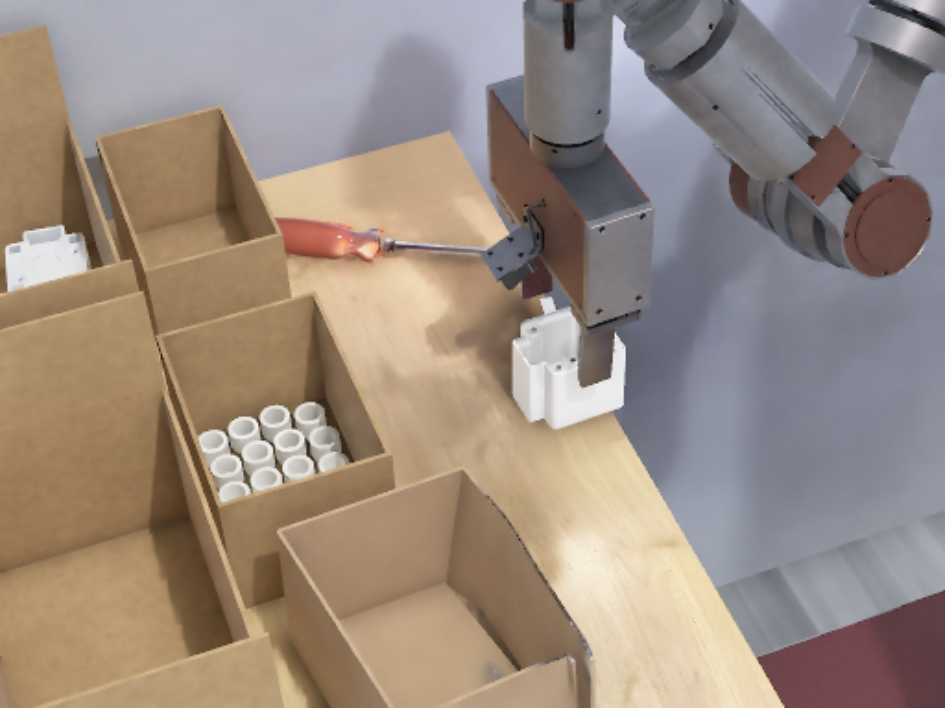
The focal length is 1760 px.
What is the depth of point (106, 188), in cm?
137.7
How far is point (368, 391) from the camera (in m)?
1.255
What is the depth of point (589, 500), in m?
1.179
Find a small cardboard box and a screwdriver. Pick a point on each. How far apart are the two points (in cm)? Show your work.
Small cardboard box: at (353, 587), depth ≈ 109.4 cm
Screwdriver: at (327, 246), depth ≈ 133.8 cm
Gap in the image plane ≈ 23.0 cm
Depth gap = 133.8 - 109.4 = 24.4 cm
Straight-line distance = √(gap in the image plane² + depth gap²) = √(23.0² + 24.4²) = 33.5 cm
